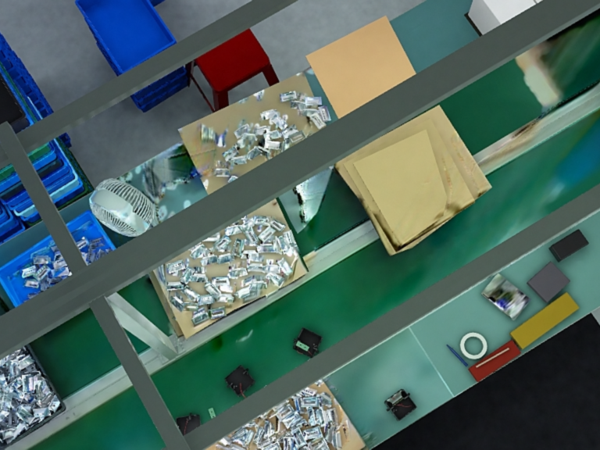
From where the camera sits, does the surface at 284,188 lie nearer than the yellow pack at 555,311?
Yes.

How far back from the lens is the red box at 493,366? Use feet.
10.8

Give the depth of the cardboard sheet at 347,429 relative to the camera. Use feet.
10.7

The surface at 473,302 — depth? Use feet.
11.0

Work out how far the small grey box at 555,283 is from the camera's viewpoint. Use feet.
11.0

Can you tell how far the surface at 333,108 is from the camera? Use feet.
11.7

